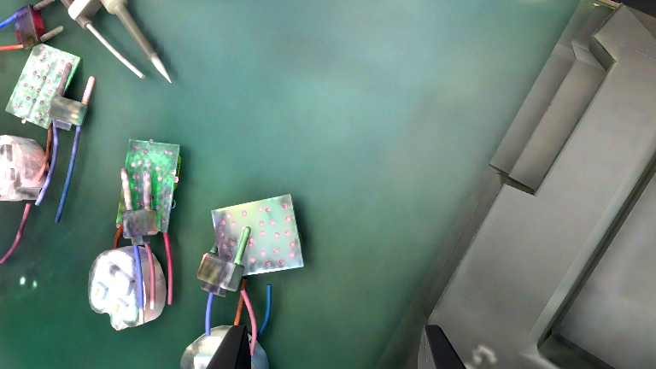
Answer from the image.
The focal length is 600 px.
(1) What distance is the soldering iron at (x=83, y=15) from the camera at?
Solution: about 12.9 in
(2) Does the gap between the lens and the spot at (x=631, y=207) exceed 10 in?
Solution: nope
(3) The wired plug at (x=31, y=24) is how far from the camera?
Solution: about 14.0 in
(4) Camera-to-spot at (x=224, y=240) range?
Solution: about 11.7 in
(5) Give an estimate of the distance between the soldering iron at (x=83, y=15) and the spot at (x=319, y=106).
Solution: about 5.7 in
